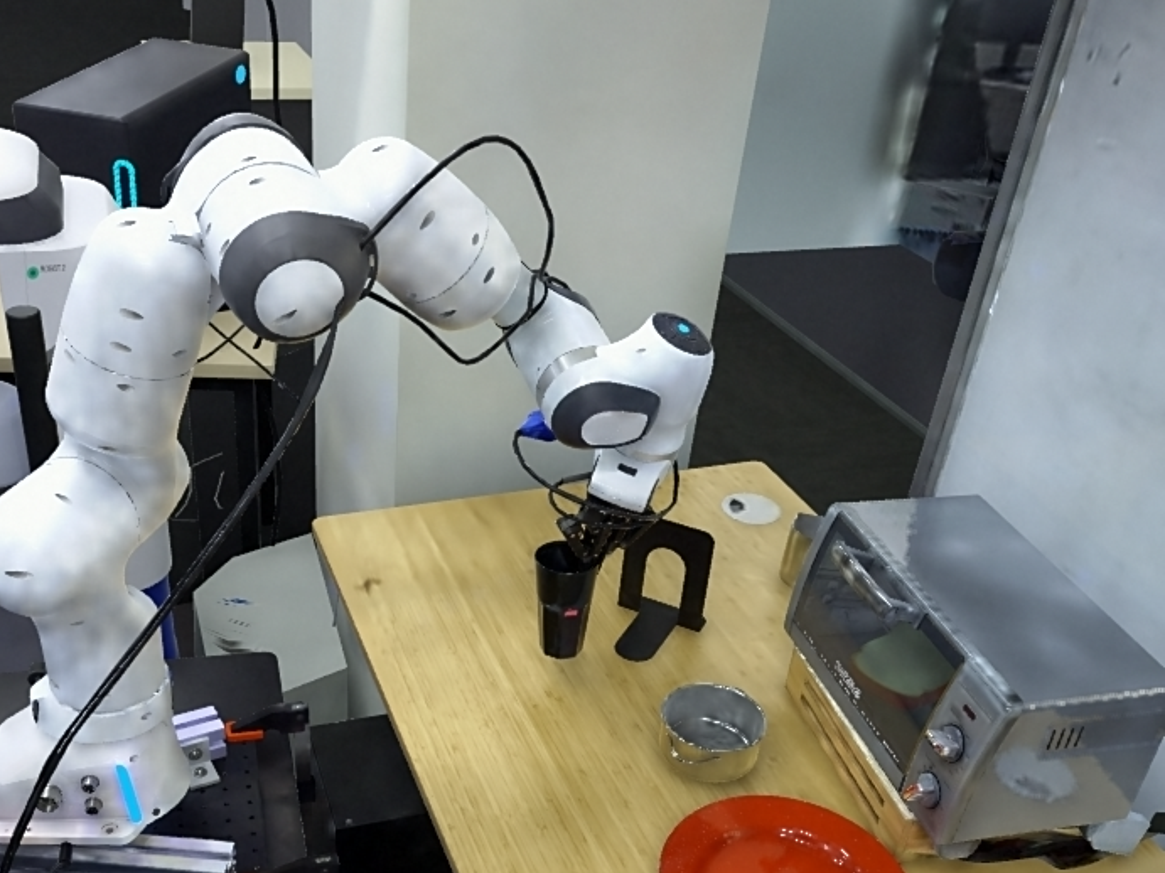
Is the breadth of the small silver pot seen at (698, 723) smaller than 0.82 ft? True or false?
True
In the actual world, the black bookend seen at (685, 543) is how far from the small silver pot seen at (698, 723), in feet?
0.8 ft
